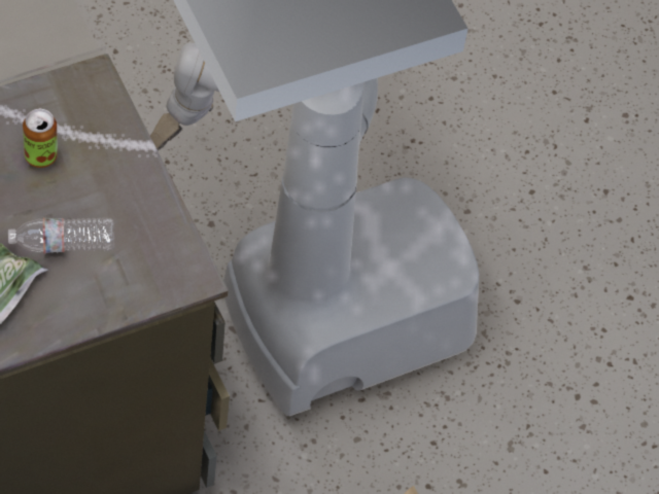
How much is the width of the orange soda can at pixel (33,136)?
I'd say 0.06 meters.

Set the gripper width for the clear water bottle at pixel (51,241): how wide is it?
Close to 0.06 meters.

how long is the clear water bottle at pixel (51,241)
Roughly 0.19 meters.

